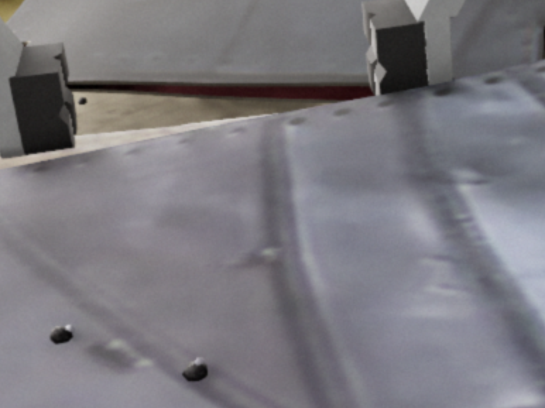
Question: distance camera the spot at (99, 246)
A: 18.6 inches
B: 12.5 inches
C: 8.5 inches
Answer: C

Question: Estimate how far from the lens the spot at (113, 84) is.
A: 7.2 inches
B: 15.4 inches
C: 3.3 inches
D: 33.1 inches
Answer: B

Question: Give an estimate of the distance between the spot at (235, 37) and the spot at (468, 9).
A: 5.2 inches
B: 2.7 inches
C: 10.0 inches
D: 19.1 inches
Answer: B

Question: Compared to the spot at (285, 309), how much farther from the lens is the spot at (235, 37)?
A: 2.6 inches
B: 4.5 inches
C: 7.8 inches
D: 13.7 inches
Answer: C

